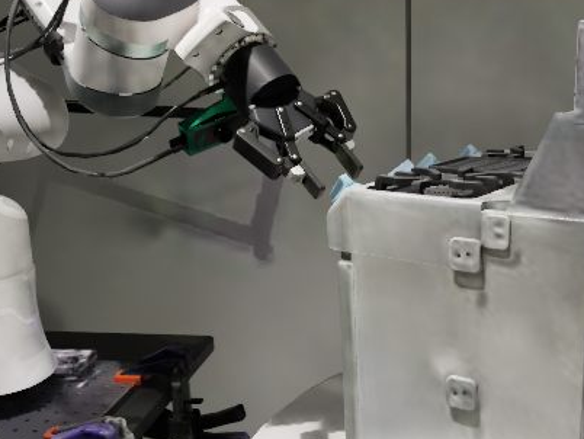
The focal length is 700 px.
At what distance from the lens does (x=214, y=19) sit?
729 millimetres

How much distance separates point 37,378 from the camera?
37.63 inches

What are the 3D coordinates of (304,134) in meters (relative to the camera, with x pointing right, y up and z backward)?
(0.016, 0.092, -0.775)

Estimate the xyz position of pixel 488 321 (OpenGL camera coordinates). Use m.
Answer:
(0.182, -0.094, -0.630)

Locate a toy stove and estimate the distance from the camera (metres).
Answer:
(451, 335), 0.657 metres

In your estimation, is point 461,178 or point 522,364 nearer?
point 522,364

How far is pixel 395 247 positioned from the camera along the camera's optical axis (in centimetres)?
68.1

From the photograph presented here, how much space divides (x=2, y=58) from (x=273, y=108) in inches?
12.43

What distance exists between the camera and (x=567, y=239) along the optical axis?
1.871 ft

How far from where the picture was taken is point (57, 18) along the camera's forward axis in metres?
0.851

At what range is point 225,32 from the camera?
0.741m

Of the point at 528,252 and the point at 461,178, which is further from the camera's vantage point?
the point at 461,178

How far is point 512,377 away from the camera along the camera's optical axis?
62.6cm

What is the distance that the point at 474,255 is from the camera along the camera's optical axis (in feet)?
2.035

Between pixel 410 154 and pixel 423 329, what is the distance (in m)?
0.930

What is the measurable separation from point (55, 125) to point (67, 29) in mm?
152

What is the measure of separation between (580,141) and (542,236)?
0.086 m
